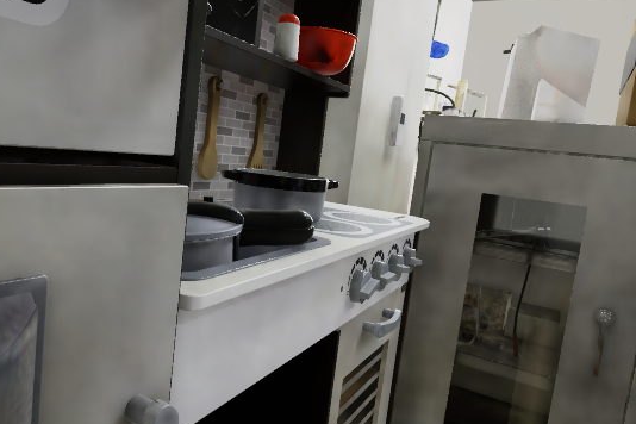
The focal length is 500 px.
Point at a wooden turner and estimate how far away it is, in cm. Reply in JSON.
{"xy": [257, 162], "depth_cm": 86.0}
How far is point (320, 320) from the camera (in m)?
0.51
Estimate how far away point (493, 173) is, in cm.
106.3
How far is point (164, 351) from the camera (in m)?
0.28
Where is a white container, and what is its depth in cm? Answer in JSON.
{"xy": [285, 49], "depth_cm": 65.3}
